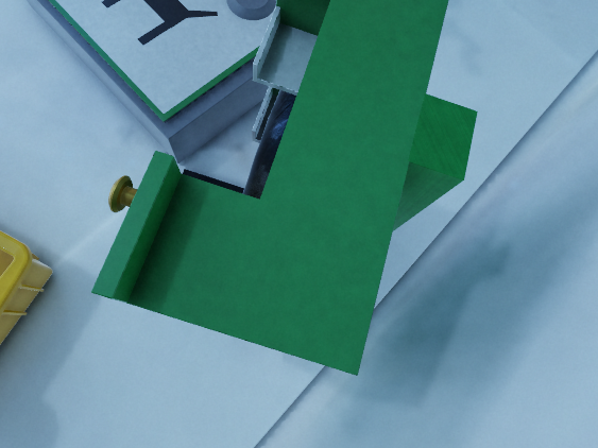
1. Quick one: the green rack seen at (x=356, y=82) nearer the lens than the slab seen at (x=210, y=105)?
Yep
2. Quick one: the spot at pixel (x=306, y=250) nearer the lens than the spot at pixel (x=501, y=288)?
Yep
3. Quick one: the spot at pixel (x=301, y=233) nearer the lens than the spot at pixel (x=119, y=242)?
Nope
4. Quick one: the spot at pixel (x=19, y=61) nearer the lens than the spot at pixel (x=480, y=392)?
Nope
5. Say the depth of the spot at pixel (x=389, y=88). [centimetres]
15.4
